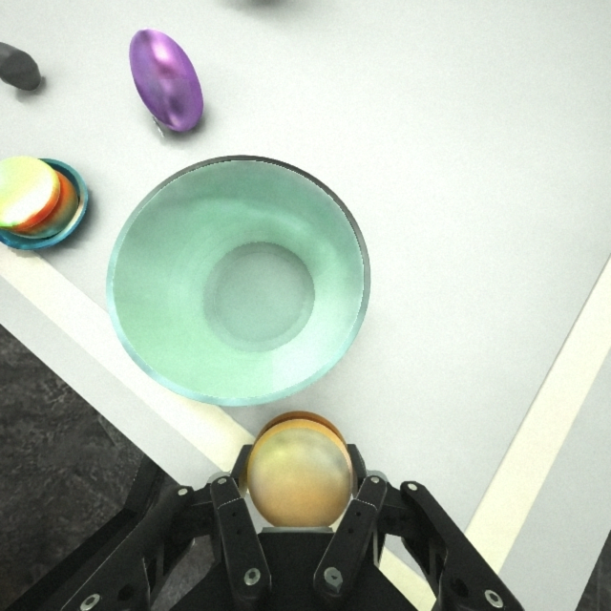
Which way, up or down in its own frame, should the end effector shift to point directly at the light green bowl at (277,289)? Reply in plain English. In the end effector's frame, the vertical direction toward the light green bowl at (277,289) is up.
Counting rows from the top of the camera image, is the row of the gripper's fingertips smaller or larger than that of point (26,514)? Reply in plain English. The row number is smaller for the gripper's fingertips.
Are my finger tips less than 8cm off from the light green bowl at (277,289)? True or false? False
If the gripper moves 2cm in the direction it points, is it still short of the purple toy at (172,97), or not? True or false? True
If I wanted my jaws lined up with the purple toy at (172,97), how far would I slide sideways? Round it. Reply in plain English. Lining my fingers up with the purple toy at (172,97) takes a sideways move of 12cm left.
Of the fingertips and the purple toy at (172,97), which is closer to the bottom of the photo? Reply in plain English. The fingertips are closer to the bottom edge than the purple toy at (172,97).
